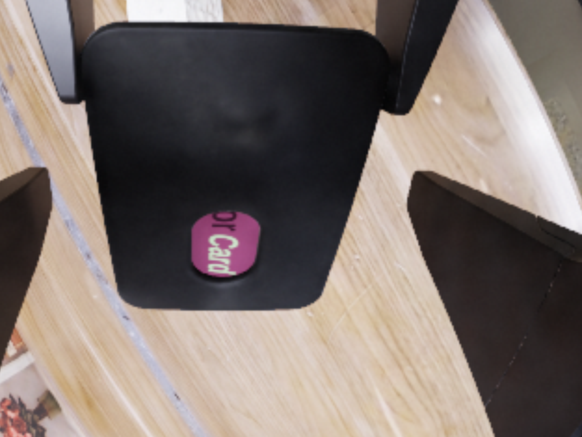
How do the point at [179, 26] and the point at [105, 10] compare, which is closer to the camera? The point at [179, 26] is closest.
The point at [506, 225] vs the point at [198, 162]: is the first one nearer the camera? Yes.
distance camera the black keycard holder located at [224, 84] Approximately 94mm.
What's the spatial distance between the black keycard holder located at [224, 84] and the point at [344, 71]? My estimate is 25mm.
does the point at [344, 71] sit further than 50mm away from the lens Yes.
the camera and the point at [179, 387] less than 1100mm apart? Yes.
